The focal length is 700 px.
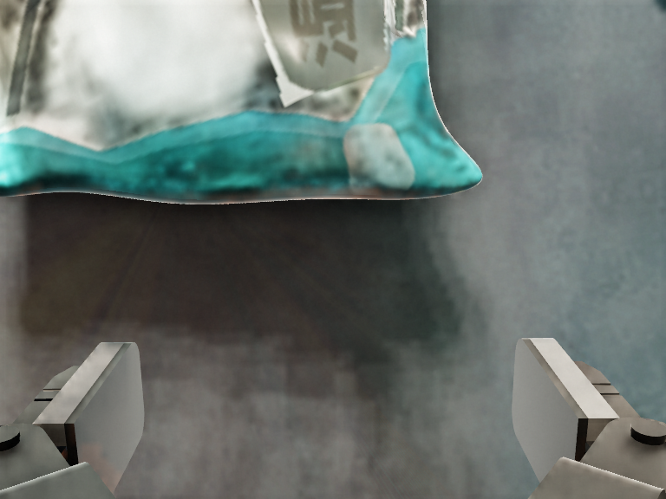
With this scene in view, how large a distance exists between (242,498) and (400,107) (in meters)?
0.15

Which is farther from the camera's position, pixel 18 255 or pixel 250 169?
pixel 18 255

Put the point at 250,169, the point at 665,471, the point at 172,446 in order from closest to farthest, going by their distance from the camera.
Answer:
1. the point at 665,471
2. the point at 250,169
3. the point at 172,446

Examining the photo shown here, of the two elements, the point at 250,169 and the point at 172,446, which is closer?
the point at 250,169

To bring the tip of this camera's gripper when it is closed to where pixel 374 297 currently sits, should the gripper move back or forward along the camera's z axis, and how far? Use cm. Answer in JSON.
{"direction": "forward", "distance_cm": 9.6}

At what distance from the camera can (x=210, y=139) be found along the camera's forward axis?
213 mm

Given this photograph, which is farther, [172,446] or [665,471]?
[172,446]

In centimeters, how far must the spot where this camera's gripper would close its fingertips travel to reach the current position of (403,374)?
10.1

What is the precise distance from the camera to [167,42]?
8.31 inches

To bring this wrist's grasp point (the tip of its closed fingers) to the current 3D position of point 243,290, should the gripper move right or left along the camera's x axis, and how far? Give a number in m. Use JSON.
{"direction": "left", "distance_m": 0.031}

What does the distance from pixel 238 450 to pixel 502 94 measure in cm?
15.8

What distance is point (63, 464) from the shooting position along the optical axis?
97mm

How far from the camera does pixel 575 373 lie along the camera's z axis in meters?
0.13

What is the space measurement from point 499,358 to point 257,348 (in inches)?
3.41

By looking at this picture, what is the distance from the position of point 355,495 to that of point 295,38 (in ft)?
0.52

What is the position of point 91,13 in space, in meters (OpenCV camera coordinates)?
(-0.074, -0.072, 0.213)

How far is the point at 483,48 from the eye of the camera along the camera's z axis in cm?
25.0

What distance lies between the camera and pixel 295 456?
0.25 m

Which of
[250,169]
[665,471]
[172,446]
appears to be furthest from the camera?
[172,446]

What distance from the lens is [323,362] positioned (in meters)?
0.25

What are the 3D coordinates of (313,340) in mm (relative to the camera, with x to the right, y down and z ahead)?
(-7, 32, 249)

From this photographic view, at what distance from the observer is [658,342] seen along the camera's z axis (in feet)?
0.82

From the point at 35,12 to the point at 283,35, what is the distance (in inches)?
3.12

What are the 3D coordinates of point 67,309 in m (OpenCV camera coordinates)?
(-0.095, 0.021, 0.248)

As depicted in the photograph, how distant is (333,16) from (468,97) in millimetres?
64

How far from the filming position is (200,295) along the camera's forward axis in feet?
0.82

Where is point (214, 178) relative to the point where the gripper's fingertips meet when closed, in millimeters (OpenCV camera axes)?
(-36, -50, 65)
